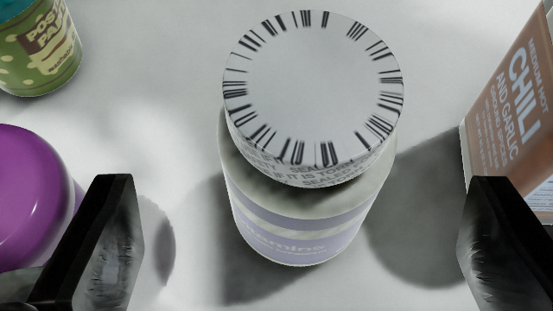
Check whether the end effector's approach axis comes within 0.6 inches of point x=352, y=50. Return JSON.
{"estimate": false}
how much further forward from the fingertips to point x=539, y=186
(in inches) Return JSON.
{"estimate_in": 1.1}
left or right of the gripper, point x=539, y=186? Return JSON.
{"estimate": "right"}
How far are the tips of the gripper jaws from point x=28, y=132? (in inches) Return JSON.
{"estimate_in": 3.0}
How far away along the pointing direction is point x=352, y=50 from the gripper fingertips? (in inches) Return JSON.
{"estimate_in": 0.6}
